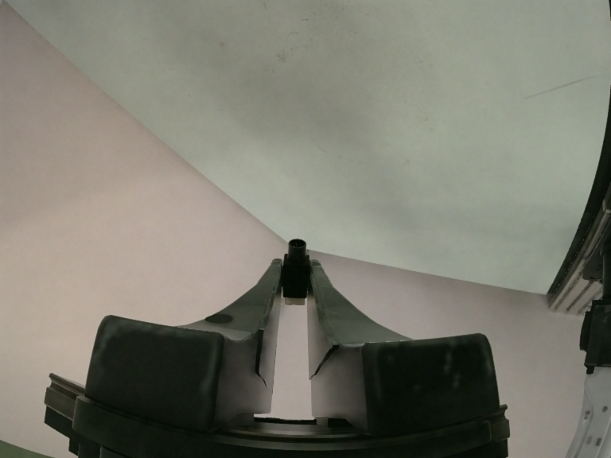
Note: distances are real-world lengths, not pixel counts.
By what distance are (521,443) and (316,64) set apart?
0.701 metres

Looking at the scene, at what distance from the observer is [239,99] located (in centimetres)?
30.6

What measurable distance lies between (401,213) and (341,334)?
0.355 meters

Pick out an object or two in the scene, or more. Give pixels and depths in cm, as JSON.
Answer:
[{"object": "black pen cap", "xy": [291, 281], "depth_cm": 14.2}]

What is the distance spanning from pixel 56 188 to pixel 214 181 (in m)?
0.378

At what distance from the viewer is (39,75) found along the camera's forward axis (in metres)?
0.303

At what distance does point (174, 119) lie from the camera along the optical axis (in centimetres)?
41.9

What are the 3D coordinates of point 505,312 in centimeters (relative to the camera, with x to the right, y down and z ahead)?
(43.3, 18.2, 45.8)

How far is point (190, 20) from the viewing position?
0.204 meters

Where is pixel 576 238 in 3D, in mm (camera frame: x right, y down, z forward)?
(362, 12, 235)

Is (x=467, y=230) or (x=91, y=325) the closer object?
(x=467, y=230)

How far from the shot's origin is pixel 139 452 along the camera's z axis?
0.020 metres

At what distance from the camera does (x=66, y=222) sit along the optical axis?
410mm

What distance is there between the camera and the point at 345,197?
421mm

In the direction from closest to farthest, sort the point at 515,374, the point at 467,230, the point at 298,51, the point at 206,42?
the point at 298,51 → the point at 206,42 → the point at 467,230 → the point at 515,374

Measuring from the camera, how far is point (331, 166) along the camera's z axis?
1.183ft

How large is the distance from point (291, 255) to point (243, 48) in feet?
0.720

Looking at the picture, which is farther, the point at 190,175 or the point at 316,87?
the point at 190,175
